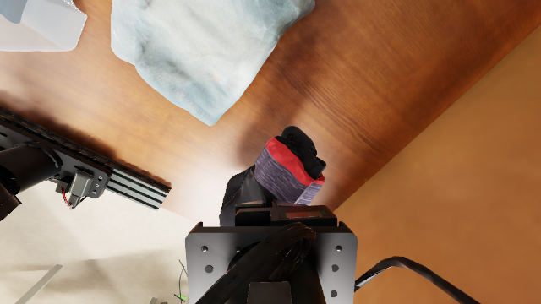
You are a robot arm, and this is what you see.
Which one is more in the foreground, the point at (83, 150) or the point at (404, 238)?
The point at (404, 238).
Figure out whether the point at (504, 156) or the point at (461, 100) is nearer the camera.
The point at (504, 156).
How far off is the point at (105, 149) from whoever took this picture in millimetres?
342 mm.
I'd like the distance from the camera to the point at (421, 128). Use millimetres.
368 mm.
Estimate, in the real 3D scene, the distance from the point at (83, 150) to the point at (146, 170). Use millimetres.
110 mm.
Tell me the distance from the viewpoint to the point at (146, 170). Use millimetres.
366 mm.
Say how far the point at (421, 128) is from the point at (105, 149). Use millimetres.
640 mm.
